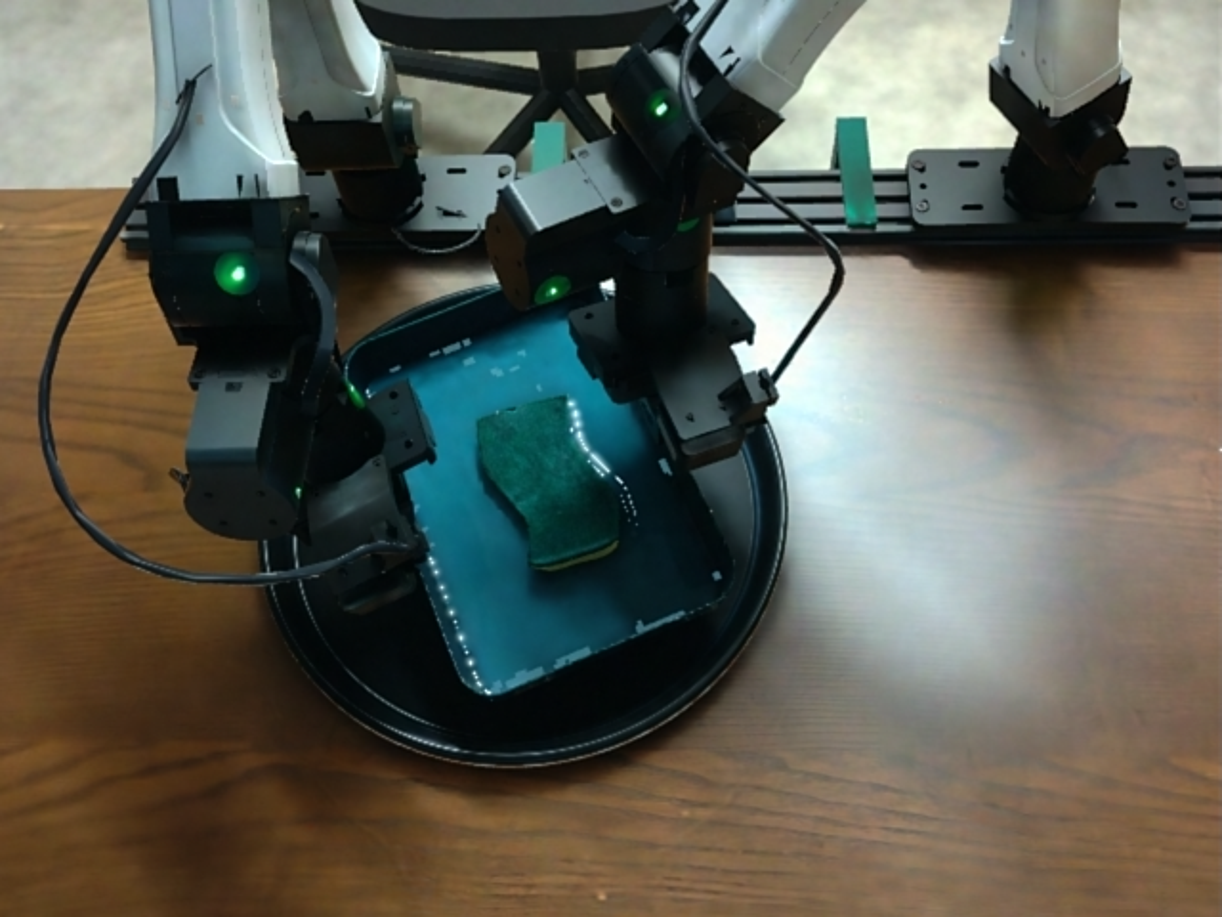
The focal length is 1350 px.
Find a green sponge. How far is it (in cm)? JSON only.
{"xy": [587, 509], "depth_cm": 87.7}
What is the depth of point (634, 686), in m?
0.88
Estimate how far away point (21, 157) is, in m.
2.08
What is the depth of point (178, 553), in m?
0.94
